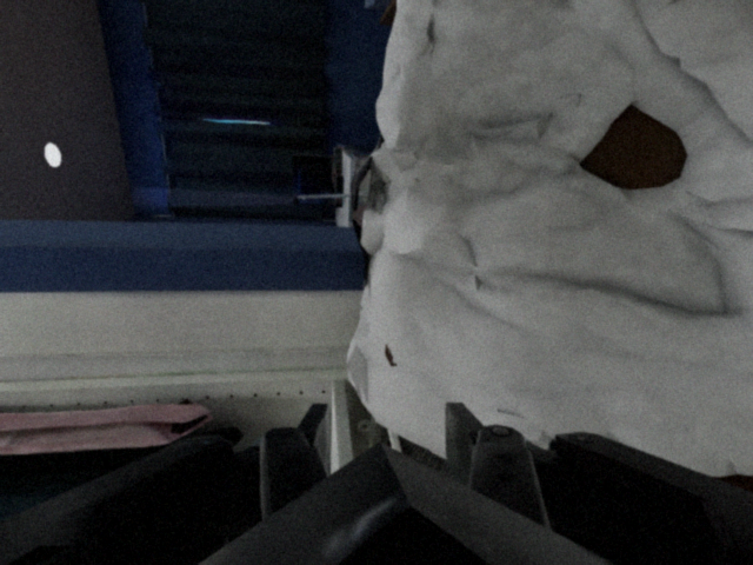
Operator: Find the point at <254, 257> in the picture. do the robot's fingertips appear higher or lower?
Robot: Lower.
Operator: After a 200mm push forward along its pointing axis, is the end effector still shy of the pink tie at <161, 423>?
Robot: Yes.
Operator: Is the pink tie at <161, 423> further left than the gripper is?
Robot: Yes.
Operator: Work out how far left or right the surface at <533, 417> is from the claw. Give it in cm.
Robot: Right 13cm.
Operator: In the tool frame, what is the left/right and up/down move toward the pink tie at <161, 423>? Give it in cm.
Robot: Left 26cm and down 9cm.
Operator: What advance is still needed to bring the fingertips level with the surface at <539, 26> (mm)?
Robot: 135mm.
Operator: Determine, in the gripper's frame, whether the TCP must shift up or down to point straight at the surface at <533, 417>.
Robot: Down.
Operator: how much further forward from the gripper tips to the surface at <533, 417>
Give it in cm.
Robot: 18cm.
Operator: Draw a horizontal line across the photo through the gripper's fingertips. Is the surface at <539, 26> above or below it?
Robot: Above.
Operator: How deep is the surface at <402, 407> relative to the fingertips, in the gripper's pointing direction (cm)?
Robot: 23cm.
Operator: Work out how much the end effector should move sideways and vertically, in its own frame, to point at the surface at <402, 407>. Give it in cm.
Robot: Right 2cm and down 5cm.
